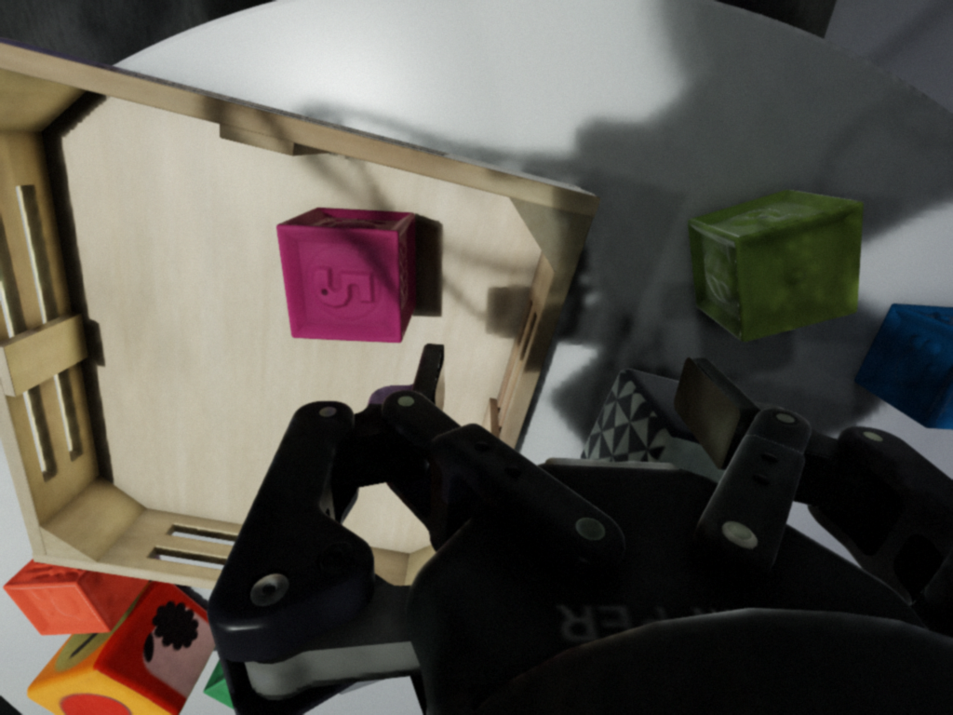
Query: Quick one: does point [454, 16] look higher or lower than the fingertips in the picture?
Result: higher
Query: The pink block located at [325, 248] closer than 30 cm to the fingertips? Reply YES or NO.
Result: YES
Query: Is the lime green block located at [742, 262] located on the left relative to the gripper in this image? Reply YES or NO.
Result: NO
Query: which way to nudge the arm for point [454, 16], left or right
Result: left
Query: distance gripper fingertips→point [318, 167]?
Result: 16.1 cm
